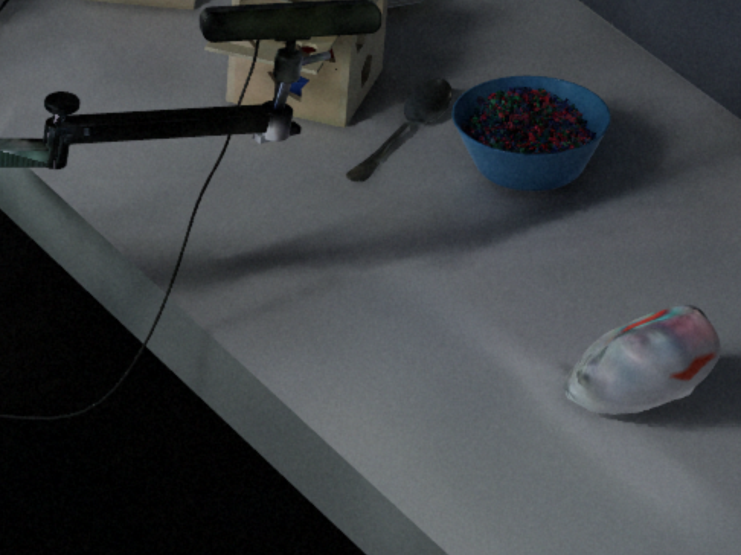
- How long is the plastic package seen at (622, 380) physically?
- 0.17 meters
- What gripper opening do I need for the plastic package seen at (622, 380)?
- 0.09 meters
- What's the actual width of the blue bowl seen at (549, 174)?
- 0.17 meters
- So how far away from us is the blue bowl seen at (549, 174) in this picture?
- 4.10 meters
